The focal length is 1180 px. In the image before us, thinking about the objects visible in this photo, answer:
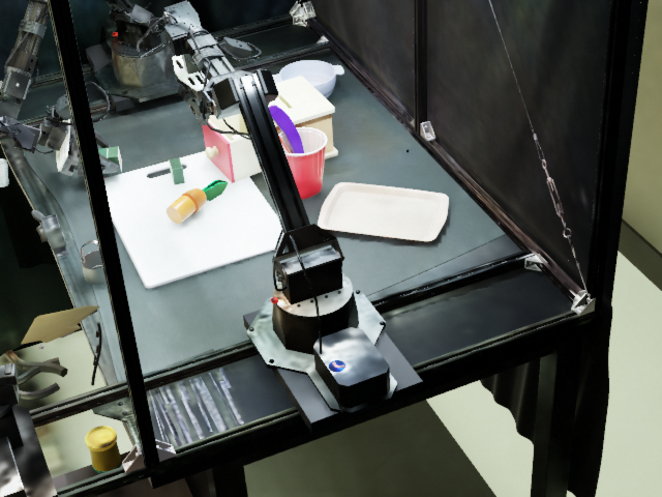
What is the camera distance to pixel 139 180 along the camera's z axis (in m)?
2.29

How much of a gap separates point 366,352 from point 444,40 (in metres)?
0.70

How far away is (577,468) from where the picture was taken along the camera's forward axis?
221.5cm

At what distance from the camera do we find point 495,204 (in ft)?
7.05

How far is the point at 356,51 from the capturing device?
2.61 m

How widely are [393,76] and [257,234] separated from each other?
1.723 feet

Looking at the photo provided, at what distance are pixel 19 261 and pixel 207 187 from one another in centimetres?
88.5

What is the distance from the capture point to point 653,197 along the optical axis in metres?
3.05

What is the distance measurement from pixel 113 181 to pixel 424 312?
2.328 ft

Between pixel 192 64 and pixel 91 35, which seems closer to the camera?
pixel 192 64

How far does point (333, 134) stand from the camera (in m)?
2.40

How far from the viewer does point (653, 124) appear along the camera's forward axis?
116.41 inches

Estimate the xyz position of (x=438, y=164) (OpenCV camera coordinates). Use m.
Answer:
(0.208, -0.164, 2.296)

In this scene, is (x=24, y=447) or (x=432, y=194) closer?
(x=24, y=447)

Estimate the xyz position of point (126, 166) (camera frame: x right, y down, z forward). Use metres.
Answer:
(-0.406, -0.163, 2.348)

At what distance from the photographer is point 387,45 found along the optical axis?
242.9 centimetres

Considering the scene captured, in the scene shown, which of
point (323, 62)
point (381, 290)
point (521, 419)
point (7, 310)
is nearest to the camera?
point (381, 290)
